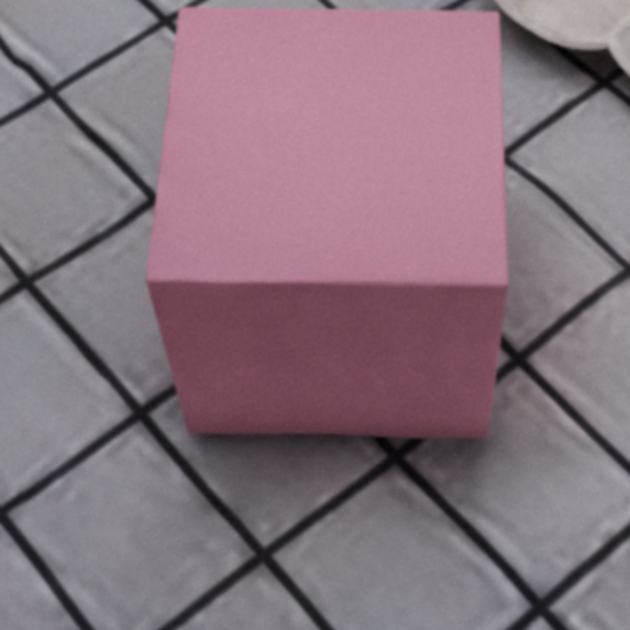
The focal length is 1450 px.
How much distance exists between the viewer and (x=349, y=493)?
329 mm

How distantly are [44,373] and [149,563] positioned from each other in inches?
2.22

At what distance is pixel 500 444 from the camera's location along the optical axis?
0.334 meters

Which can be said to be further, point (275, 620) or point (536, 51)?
point (536, 51)

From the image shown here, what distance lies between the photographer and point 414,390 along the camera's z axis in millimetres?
316

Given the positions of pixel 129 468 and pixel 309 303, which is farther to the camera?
pixel 129 468

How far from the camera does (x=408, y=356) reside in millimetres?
303

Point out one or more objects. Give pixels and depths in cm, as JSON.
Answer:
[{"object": "pink cube", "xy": [290, 219], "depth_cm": 28.6}]

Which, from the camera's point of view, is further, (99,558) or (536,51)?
(536,51)

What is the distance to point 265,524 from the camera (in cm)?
32.4

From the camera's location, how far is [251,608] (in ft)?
1.029

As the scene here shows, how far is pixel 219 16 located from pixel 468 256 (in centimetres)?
8.1

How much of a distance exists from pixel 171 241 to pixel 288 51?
0.172ft

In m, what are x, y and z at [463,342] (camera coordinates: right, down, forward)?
(0.030, 0.006, 0.297)

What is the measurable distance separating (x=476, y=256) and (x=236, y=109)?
0.199 ft

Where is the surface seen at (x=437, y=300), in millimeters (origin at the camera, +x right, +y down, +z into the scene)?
(24, -3, 283)

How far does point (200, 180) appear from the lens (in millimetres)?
292

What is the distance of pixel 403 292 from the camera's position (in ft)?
0.920
